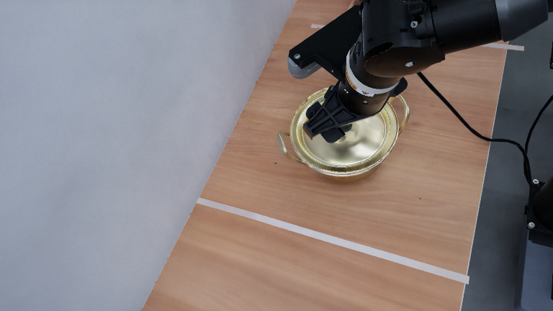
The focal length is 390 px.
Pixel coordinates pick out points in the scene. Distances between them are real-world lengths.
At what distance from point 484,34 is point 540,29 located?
1.088m

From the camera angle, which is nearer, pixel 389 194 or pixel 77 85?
pixel 77 85

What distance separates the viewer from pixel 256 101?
2.567 feet

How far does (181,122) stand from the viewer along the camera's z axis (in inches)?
23.65

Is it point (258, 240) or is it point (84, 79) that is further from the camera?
point (258, 240)

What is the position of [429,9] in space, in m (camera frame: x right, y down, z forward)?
(0.117, -0.112, 0.301)

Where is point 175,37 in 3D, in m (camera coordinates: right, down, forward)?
(-0.140, -0.163, 0.542)

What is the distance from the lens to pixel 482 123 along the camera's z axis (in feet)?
2.144

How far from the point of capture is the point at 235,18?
678 millimetres

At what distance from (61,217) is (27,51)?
0.598 feet

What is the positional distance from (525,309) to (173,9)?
104.5cm

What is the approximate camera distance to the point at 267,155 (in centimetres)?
71.2

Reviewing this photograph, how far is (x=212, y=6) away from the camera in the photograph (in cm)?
60.7

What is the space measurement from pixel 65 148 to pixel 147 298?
1.026 feet

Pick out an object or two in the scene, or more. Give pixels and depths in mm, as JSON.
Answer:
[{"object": "pot", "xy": [365, 175], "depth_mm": 625}]

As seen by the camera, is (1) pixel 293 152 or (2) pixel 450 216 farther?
(1) pixel 293 152

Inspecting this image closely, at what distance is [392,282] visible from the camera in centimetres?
56.0

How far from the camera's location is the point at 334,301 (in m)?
0.564
